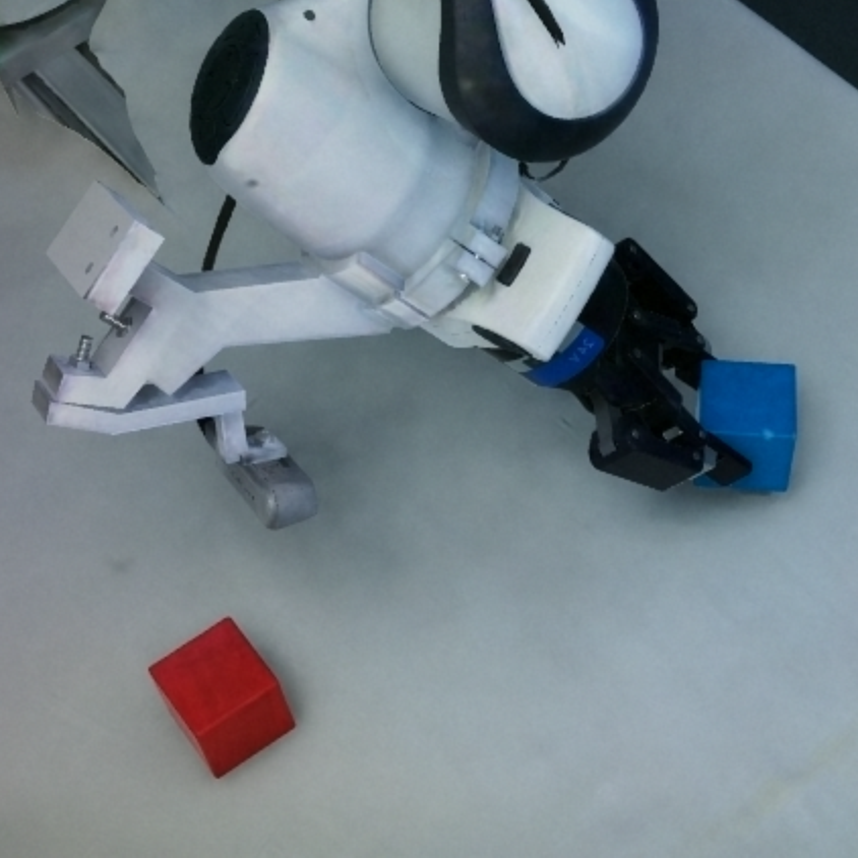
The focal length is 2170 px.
Prompt: Is the red cube at column 210, row 682's width bigger than 3.2 cm? (Y/N)
Response: Y

